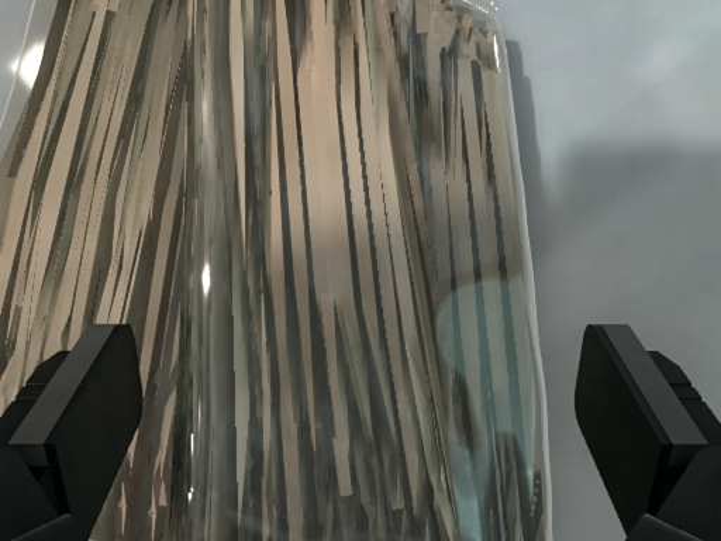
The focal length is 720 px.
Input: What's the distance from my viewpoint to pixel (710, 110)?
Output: 17.6 centimeters
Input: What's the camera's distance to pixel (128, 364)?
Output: 13.4 centimeters
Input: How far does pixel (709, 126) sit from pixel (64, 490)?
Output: 16.2 centimeters
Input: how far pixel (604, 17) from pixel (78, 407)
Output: 14.3 centimeters
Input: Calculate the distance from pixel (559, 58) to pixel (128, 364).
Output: 12.0 centimeters
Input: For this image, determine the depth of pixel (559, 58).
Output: 17.3 centimeters
